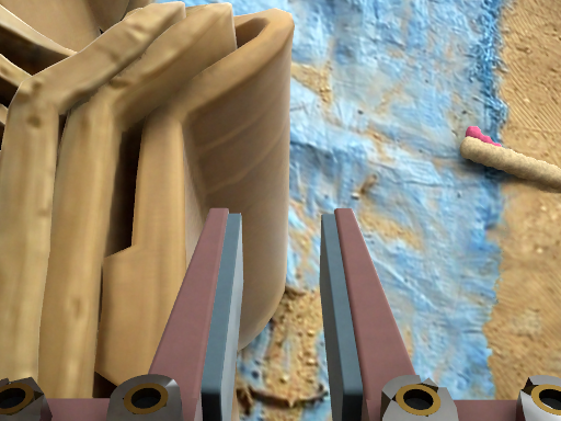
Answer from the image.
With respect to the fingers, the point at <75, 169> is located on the left.
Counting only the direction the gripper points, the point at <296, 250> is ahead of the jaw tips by 323mm.
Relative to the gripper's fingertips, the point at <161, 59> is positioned 36mm left, 31mm up and 61mm forward.
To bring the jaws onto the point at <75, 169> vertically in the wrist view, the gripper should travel 6mm up.
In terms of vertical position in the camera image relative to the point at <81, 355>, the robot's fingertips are further up.
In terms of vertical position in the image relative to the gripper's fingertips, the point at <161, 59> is further up.
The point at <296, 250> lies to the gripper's right.
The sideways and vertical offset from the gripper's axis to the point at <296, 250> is 13mm right and 187mm down.
